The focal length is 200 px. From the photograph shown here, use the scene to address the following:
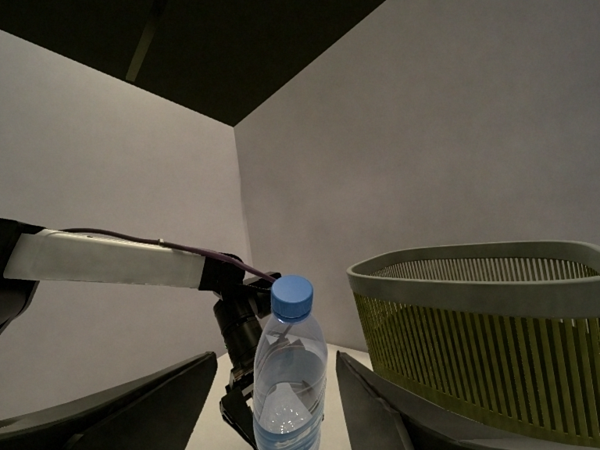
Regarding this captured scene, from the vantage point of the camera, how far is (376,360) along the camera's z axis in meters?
0.248

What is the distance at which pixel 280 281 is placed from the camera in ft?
0.508

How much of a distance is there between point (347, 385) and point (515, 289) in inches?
5.99

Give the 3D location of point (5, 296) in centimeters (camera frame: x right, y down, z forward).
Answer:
(-31.7, 7.7, 21.1)

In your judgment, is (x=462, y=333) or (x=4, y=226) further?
(x=4, y=226)

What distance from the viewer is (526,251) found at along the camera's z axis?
29.3cm

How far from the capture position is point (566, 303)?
0.434 ft

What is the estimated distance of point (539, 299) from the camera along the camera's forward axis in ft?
0.452

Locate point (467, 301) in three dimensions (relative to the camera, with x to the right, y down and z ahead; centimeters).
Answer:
(13.8, 6.3, 16.2)

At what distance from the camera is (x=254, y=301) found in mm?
345

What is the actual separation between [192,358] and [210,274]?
0.742ft

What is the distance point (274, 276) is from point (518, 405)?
43.3 centimetres

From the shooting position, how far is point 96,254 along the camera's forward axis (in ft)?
0.779

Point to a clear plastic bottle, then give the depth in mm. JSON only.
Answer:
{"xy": [302, 394], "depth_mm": 151}

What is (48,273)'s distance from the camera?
0.700ft

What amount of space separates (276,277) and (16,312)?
319mm

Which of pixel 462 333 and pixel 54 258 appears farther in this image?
pixel 54 258

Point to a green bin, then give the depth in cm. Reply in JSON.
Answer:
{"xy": [497, 354], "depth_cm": 32.3}

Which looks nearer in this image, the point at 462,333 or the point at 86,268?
the point at 462,333
